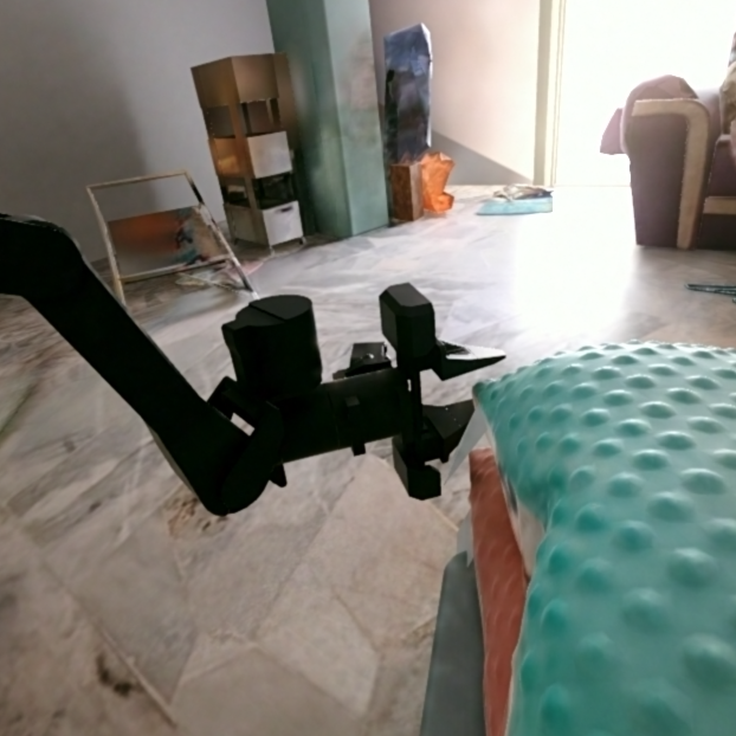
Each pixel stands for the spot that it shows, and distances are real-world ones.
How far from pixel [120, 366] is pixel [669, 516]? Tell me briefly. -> Estimated: 28.0 cm.
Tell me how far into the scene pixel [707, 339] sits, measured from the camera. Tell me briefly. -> It's about 127.8 cm away.
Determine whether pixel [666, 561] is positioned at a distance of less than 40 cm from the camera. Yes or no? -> yes
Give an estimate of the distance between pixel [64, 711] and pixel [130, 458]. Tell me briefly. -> Just about 53.5 cm.
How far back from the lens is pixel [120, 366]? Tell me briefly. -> Close to 29.9 cm.
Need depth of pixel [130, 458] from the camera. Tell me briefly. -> The depth is 110.4 cm.
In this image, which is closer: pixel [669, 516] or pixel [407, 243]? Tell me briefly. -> Pixel [669, 516], I think.
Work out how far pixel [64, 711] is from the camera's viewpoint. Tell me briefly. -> Maybe 64.0 cm.
